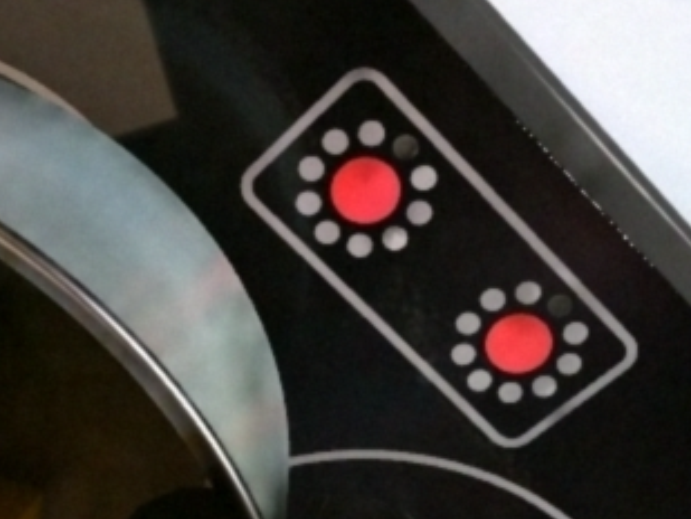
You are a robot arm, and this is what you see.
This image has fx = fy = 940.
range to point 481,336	15.8 cm
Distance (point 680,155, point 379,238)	4.8 cm
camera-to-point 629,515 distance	17.1 cm
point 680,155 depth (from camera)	15.1 cm
